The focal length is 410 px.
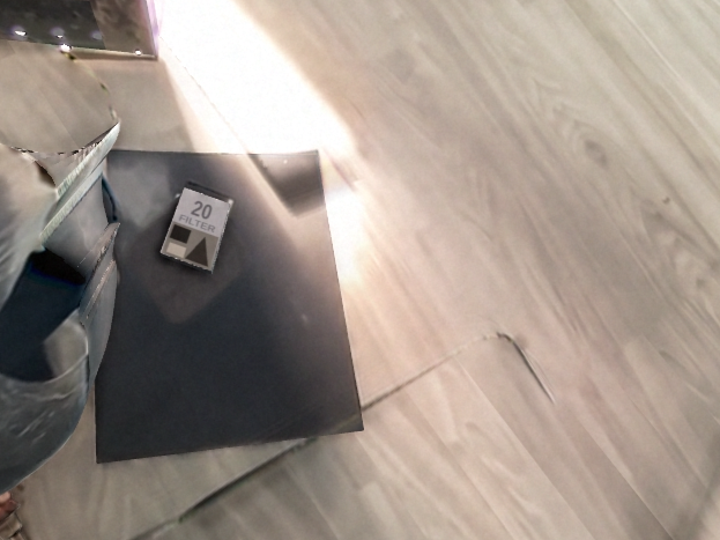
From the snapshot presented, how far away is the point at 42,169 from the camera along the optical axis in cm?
20.2

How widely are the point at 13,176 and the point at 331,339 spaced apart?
28.6 cm

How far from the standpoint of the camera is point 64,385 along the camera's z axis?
23.6 centimetres

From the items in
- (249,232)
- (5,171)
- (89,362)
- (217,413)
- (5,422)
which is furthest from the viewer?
(249,232)

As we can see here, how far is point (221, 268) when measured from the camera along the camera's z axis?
1.225ft

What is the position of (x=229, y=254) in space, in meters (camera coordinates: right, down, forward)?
(-0.133, -0.014, 0.379)

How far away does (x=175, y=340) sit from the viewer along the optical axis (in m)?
0.344

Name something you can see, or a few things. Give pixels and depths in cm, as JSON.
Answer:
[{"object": "small box", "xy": [188, 248], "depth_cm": 35.3}, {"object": "black sheet", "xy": [276, 384], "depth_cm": 36.8}, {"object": "red screwdriver", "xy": [6, 516], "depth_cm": 25.9}]

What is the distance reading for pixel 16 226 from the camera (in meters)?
0.189

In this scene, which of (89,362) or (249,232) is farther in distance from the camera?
(249,232)

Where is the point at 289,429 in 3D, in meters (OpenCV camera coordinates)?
(-0.070, 0.143, 0.363)

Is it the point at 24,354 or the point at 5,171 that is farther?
the point at 24,354

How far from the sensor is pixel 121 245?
34.5 centimetres

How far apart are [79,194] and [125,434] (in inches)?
8.00

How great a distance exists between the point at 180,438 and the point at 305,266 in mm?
192

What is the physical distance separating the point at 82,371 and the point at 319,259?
0.760ft

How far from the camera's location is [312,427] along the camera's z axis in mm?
371

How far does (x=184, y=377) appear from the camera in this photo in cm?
34.1
